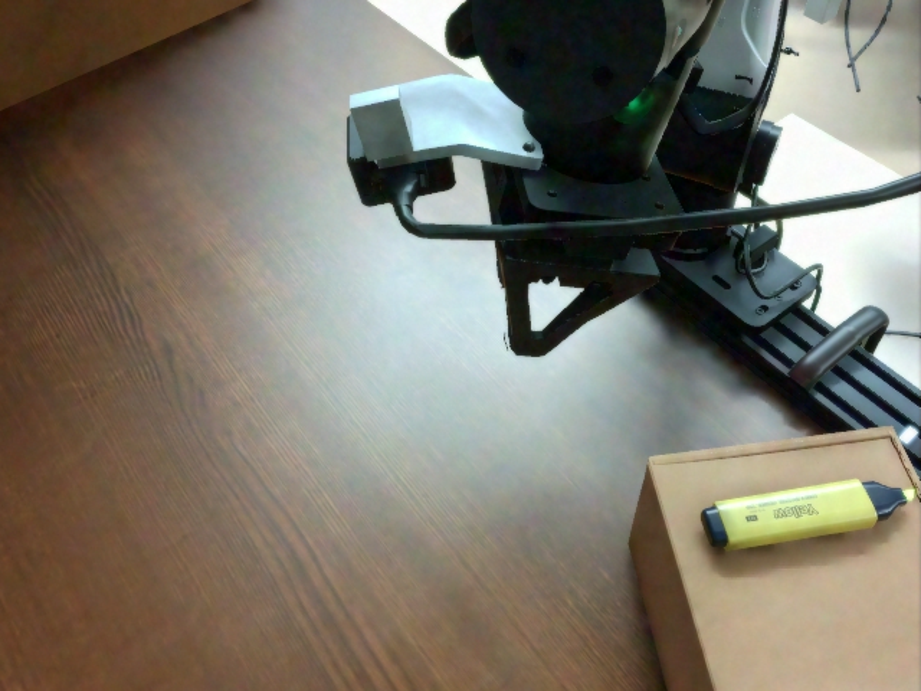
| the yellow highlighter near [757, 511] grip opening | 0.024 m. |
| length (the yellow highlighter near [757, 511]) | 0.110 m. |
